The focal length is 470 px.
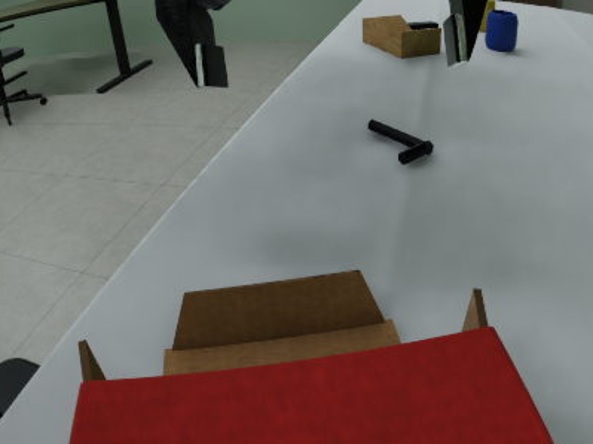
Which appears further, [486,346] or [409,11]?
[409,11]

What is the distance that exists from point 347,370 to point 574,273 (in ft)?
0.565

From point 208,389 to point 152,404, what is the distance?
0.49 inches

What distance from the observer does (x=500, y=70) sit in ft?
1.537

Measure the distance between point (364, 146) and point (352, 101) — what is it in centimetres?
8.7

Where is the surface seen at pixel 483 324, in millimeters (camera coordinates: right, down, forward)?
(50, 27, 117)

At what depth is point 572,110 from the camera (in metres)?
0.377

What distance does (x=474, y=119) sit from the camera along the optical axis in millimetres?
362

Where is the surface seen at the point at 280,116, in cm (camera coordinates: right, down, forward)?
(-1.3, -8.6, 38.2)

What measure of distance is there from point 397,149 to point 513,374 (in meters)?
0.248

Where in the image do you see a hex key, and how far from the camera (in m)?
(388,131), 0.331 m

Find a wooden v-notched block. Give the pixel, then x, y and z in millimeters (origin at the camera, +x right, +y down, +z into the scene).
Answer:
(393, 27), at (122, -241, 550)

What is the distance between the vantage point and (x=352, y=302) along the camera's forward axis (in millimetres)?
188

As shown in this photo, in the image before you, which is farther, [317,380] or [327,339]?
[327,339]

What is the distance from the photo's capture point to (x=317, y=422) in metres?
0.087

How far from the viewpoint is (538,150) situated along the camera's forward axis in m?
0.315

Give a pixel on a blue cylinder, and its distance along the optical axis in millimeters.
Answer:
(503, 37), 515 millimeters

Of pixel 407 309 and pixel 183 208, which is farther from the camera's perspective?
pixel 183 208

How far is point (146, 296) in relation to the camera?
21.7 cm

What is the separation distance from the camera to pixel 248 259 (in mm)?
236
